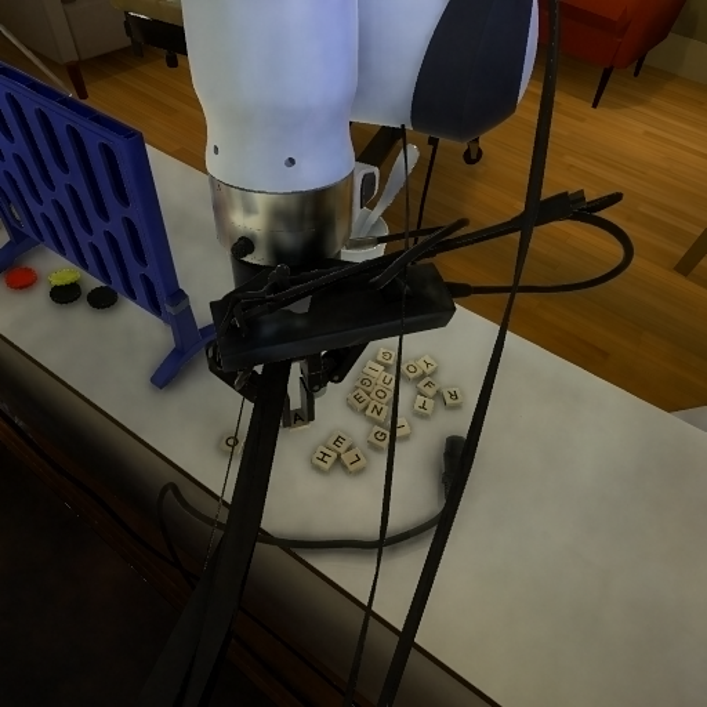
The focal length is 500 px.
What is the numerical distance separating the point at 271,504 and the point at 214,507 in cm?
9.8

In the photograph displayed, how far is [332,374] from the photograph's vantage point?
1.363 ft

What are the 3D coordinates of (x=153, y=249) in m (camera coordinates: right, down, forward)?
(-0.166, -0.087, 0.416)

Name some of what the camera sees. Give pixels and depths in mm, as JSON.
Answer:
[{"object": "black power cord", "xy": [189, 511], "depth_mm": 442}, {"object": "black disc", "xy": [105, 298], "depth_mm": 568}]

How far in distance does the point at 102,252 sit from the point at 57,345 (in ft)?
0.419

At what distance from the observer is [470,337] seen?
59.4 centimetres

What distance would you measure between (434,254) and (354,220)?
79 millimetres

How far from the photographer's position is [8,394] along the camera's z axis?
84.9cm

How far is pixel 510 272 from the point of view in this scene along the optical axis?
162.1 centimetres

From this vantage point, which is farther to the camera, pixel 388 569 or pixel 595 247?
pixel 595 247

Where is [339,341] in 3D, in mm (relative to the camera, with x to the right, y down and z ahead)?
(-8, -6, 276)

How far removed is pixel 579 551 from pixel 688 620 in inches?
3.80

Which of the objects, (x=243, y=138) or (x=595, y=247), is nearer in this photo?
(x=243, y=138)

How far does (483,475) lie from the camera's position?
485 millimetres

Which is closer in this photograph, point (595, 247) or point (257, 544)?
point (257, 544)

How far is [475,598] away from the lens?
0.415 meters

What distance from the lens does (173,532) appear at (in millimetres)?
799

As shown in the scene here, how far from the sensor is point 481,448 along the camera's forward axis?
503 mm
